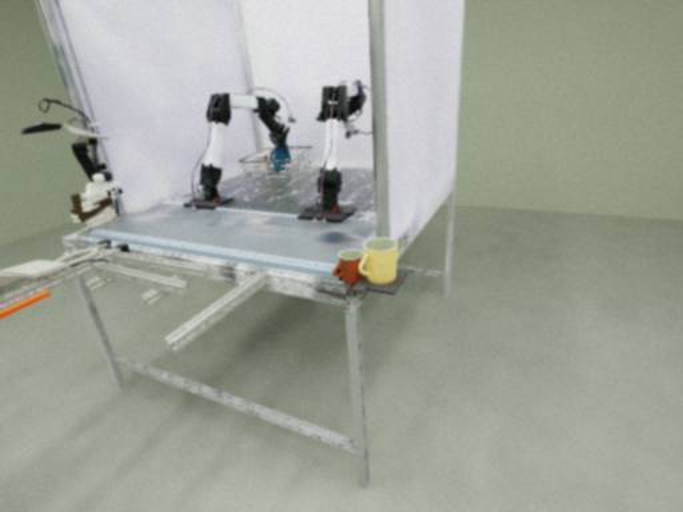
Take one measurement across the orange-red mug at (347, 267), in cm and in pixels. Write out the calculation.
Physical size ≈ 8.9 cm
Endpoints: (347, 282), (349, 249)
Size in pixels = sqrt((349 - 347)^2 + (282 - 249)^2) = 33 px
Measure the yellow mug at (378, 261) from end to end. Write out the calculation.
Physical size ≈ 12.3 cm
Endpoints: (378, 237), (378, 284)
Size in pixels = 284 - 237 = 47 px
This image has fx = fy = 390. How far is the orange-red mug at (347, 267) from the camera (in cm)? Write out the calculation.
Depth = focal length * physical size / size in pixels = 390 * 8.9 / 33 = 105.2 cm
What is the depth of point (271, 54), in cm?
221.0
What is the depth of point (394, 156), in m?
1.129
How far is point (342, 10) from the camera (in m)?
1.948
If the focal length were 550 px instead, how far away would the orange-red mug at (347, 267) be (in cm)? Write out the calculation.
Depth = focal length * physical size / size in pixels = 550 * 8.9 / 33 = 148.3 cm
